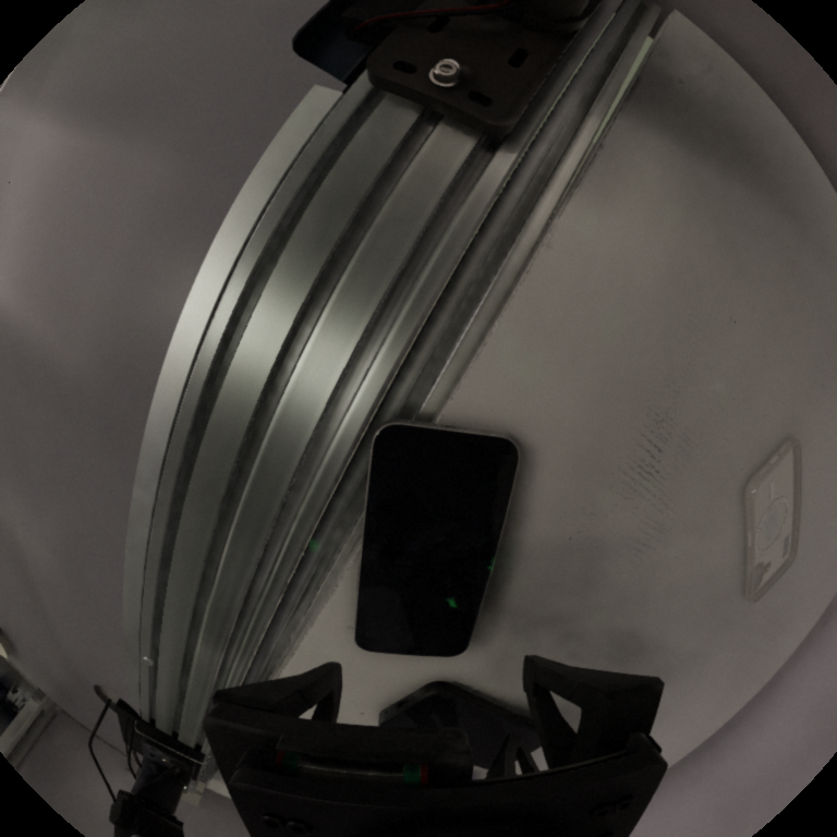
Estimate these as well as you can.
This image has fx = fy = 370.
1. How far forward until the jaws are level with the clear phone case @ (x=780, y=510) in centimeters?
roughly 5.3 cm
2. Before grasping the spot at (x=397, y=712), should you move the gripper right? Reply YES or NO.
NO
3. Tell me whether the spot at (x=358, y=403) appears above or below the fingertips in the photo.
above
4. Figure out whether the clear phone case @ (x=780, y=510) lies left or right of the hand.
right
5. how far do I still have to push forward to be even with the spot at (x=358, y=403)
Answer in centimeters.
roughly 0.7 cm
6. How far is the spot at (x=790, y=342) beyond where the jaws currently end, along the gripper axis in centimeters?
roughly 1.2 cm
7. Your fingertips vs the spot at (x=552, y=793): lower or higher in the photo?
higher
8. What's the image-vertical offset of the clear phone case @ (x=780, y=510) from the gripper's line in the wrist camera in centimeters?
up by 4.5 cm
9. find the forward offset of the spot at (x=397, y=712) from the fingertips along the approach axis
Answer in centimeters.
roughly 7.8 cm
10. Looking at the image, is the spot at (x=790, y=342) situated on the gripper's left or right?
right
